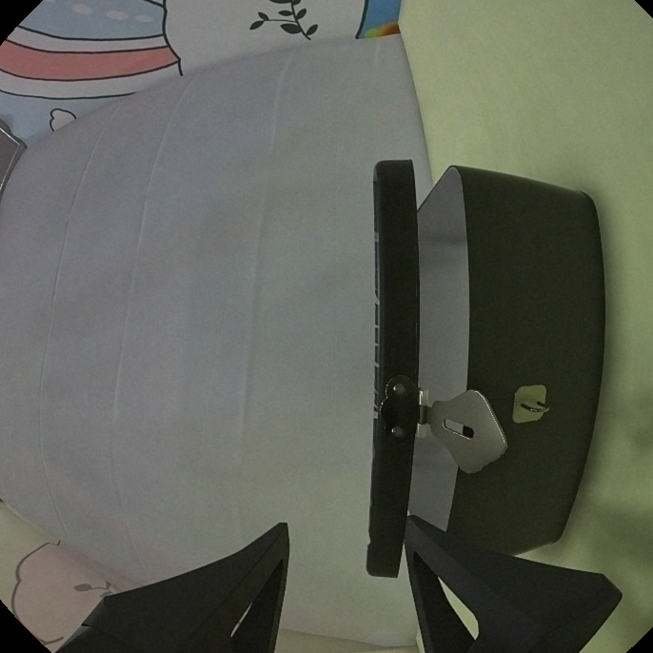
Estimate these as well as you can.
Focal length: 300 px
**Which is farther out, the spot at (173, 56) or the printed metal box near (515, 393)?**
The spot at (173, 56).

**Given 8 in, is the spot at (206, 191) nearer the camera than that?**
No.

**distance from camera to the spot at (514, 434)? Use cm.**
Approx. 9 cm.

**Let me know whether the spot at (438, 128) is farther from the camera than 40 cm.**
No.

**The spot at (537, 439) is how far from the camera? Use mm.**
Approx. 85 mm.

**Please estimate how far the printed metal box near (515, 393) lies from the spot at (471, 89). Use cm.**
Approx. 23 cm.

